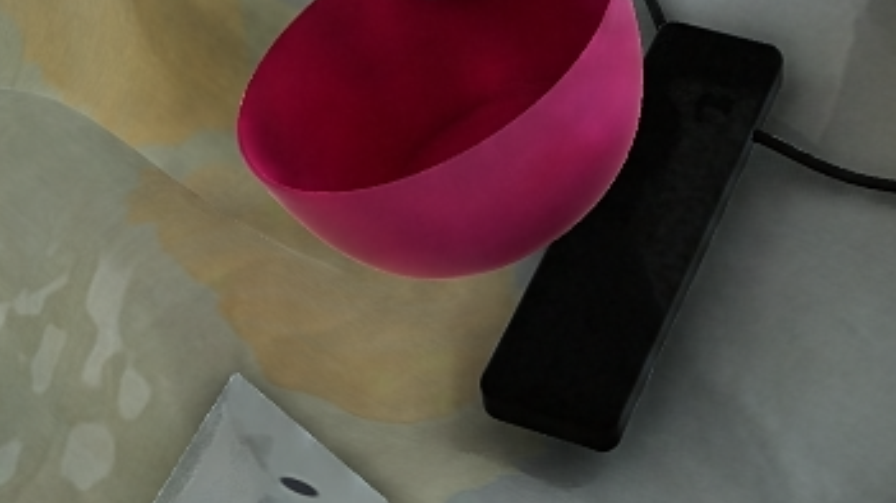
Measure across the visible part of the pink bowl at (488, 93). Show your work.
Real span ≈ 11.6 cm
Edges: (258, 180), (637, 33)
Span in pixels = √((637 − 258)² + (180 − 33)²) = 407 px
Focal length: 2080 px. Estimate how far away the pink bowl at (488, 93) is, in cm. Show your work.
Depth = focal length × real span / span in pixels = 2080 × 11.6 / 407 = 59.3 cm
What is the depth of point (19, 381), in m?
0.680
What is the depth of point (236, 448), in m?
0.614
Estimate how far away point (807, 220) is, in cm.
67.3
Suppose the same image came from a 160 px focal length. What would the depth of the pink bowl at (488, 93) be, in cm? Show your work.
Depth = focal length × real span / span in pixels = 160 × 11.6 / 407 = 4.6 cm
